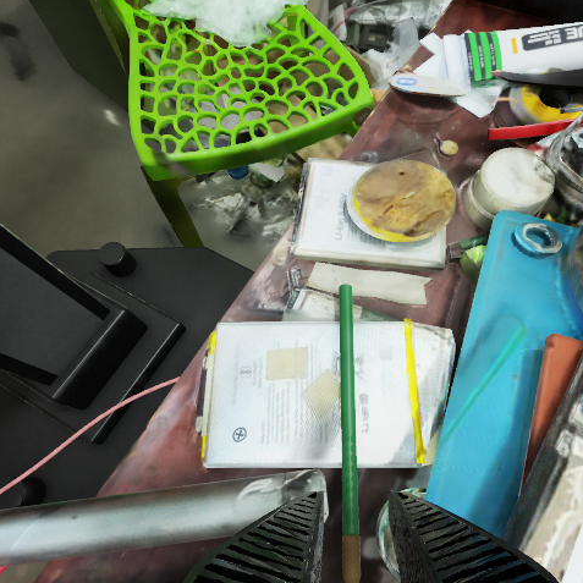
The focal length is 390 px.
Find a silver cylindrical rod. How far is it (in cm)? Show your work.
Pixel: (98, 515)
Endpoints: (90, 497), (97, 553)
Size in the image = √((97 − 90)² + (553 − 497)²) = 56 px
Physical size ≈ 2.1 cm
Depth = focal length × physical size / size in the image = 390 × 2.1 / 56 = 14.6 cm
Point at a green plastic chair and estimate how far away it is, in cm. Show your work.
Pixel: (234, 155)
Endpoints: (130, 126), (359, 64)
Size in the image = √((359 − 130)² + (126 − 64)²) = 237 px
Physical size ≈ 41.7 cm
Depth = focal length × physical size / size in the image = 390 × 41.7 / 237 = 68.6 cm
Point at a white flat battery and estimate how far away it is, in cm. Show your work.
Pixel: (280, 375)
Endpoints: (266, 321), (268, 468)
Size in the image = √((268 − 266)² + (468 − 321)²) = 147 px
Physical size ≈ 6.7 cm
Depth = focal length × physical size / size in the image = 390 × 6.7 / 147 = 17.8 cm
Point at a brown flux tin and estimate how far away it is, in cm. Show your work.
Pixel: (397, 209)
Endpoints: (347, 200), (455, 200)
Size in the image = 455 − 347 = 108 px
Physical size ≈ 5.7 cm
Depth = focal length × physical size / size in the image = 390 × 5.7 / 108 = 20.6 cm
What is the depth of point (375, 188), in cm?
20.9
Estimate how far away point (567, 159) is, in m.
0.20
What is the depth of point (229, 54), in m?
0.78
